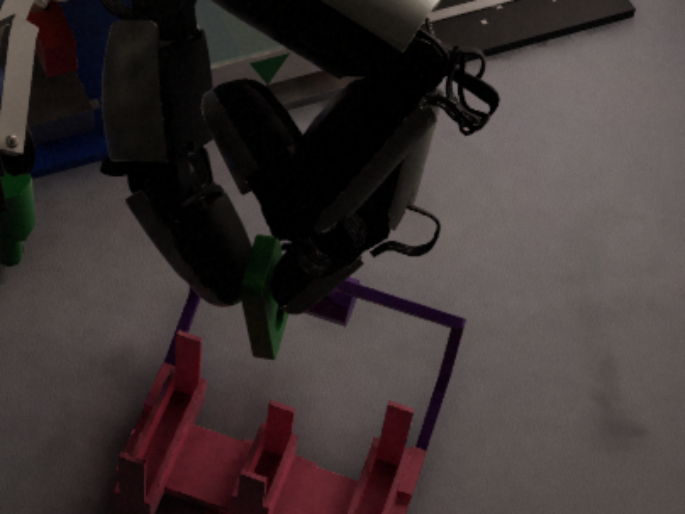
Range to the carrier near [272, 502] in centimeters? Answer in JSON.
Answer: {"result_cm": 61.6}
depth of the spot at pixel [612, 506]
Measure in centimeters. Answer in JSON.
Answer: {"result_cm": 65.9}
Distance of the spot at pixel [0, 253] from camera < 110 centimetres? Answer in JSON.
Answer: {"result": true}
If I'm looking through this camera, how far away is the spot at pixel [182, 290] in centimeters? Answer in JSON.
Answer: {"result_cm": 70.1}
